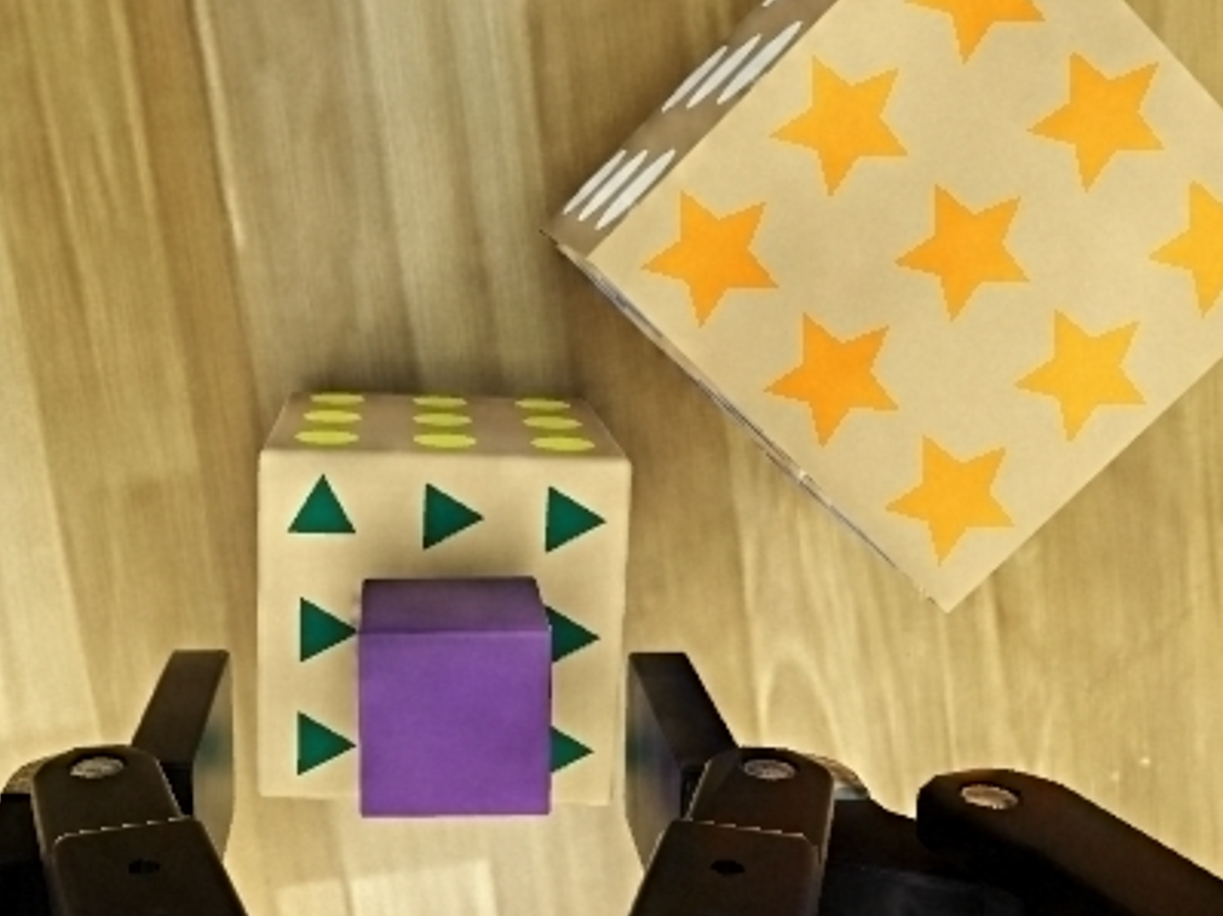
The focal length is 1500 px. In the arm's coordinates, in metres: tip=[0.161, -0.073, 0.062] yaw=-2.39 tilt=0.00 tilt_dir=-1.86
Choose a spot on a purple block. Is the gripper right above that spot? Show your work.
Purple block: pixel (476, 638)
Spot straight below the gripper: (429, 696)
Offset right in the image ≈ 0.006 m
Offset up in the image ≈ 0.008 m
Image right, in the arm's axes = (cos(yaw), sin(yaw)) = (cos(-2.39), sin(-2.39)) = (-0.731, -0.683)
Image up, in the arm's axes = (-sin(yaw), cos(yaw)) = (0.683, -0.731)
Move = offset right · image right + offset up · image up = 0.006 · (-0.731, -0.683) + 0.008 · (0.683, -0.731) = (0.001, -0.010) m
Target = tip + move = (0.161, -0.073) + (0.001, -0.010) = (0.162, -0.083) m
Length of the move = √(0.001² + (-0.010)²) = 0.010 m
Lined up (within 0.02 m)? 0.010 < 0.02, so yes
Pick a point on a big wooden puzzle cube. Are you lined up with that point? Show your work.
Big wooden puzzle cube: pixel (875, 301)
Spot straight below the gripper: (429, 696)
Offset right in the image ≈ 0.058 m
Offset up in the image ≈ 0.050 m
Image right, in the arm's axes = (cos(yaw), sin(yaw)) = (cos(-2.39), sin(-2.39)) = (-0.731, -0.683)
Image up, in the arm's axes = (-sin(yaw), cos(yaw)) = (0.683, -0.731)
Move = offset right · image right + offset up · image up = 0.058 · (-0.731, -0.683) + 0.050 · (0.683, -0.731) = (-0.008, -0.076) m
Target = tip + move = (0.161, -0.073) + (-0.008, -0.076) = (0.153, -0.149) m
Length of the move = √((-0.008)² + (-0.076)²) = 0.076 m
Lined up (within 0.02 m)? 0.076 ≥ 0.02, so no
